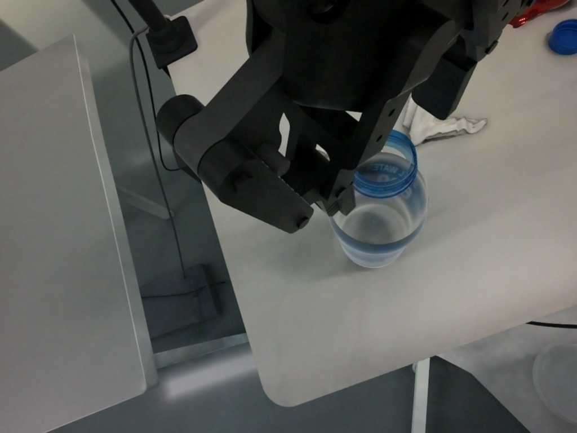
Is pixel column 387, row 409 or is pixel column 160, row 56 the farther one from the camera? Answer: pixel column 387, row 409
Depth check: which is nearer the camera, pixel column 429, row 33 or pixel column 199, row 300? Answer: pixel column 429, row 33
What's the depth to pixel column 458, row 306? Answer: about 333 mm
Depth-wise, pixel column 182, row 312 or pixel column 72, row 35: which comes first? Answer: pixel column 72, row 35
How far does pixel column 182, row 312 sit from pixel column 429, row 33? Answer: about 1204 mm
